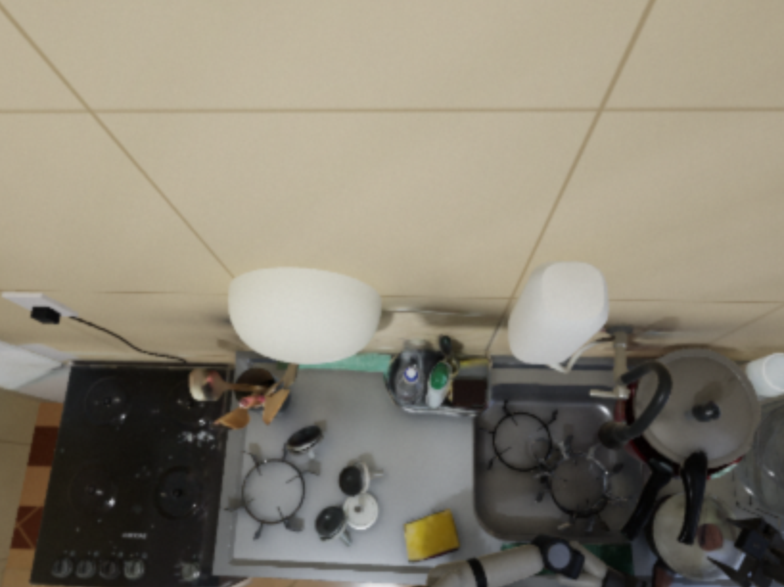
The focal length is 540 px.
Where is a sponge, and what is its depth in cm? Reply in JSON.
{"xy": [441, 524], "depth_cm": 124.7}
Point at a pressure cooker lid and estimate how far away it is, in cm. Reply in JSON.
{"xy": [685, 428], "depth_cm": 112.5}
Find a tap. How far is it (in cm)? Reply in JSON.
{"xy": [625, 432], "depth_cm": 91.5}
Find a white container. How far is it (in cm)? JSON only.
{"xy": [760, 373], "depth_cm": 113.5}
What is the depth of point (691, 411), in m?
1.096
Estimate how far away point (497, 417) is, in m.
1.433
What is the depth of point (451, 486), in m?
1.291
